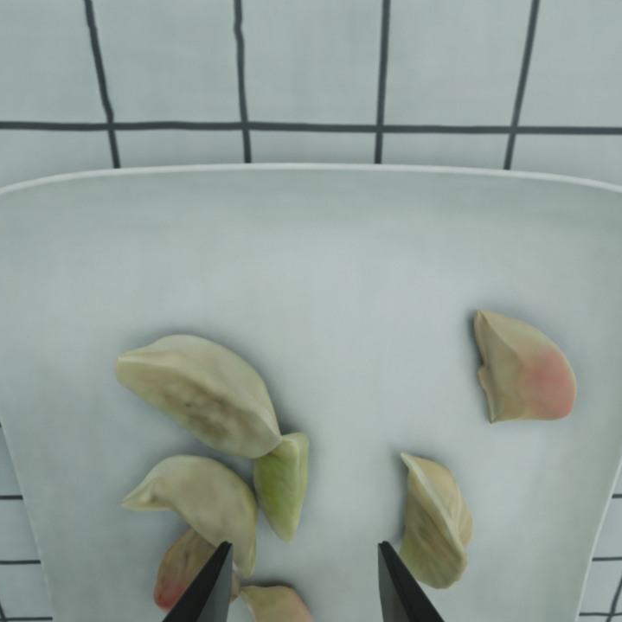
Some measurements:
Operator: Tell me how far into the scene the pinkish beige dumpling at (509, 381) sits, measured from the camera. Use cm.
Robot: 10.5 centimeters
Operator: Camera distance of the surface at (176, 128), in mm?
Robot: 105 millimeters
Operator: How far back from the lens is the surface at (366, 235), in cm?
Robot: 10.7 centimeters
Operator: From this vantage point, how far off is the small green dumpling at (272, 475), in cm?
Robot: 11.3 centimeters
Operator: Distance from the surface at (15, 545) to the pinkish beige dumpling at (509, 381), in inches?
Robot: 9.4 inches
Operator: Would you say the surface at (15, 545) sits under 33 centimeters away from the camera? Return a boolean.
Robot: True
